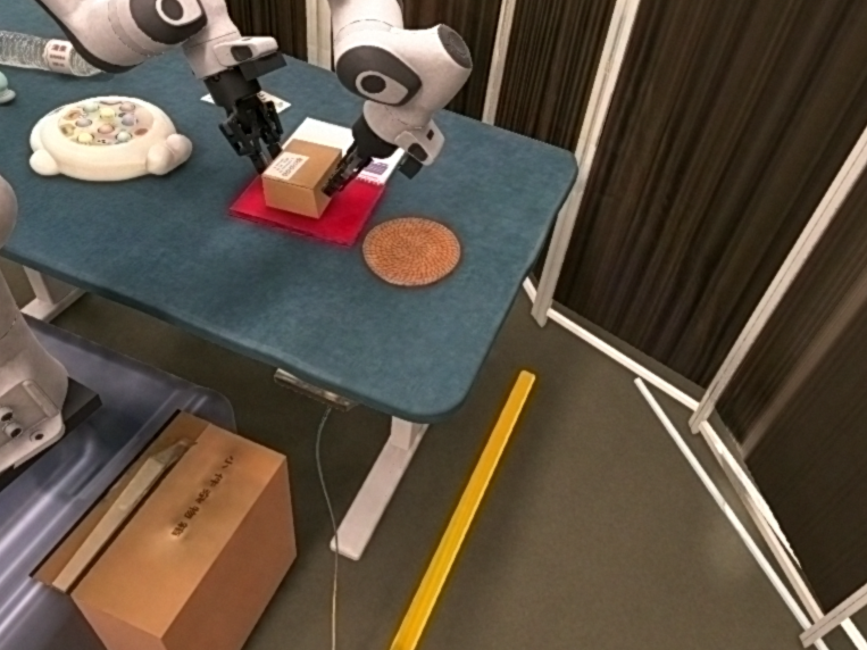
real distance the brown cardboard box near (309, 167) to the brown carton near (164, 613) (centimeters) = 67.6
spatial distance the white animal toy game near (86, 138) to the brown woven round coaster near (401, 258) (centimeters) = 55.0
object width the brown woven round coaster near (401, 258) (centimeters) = 15.8
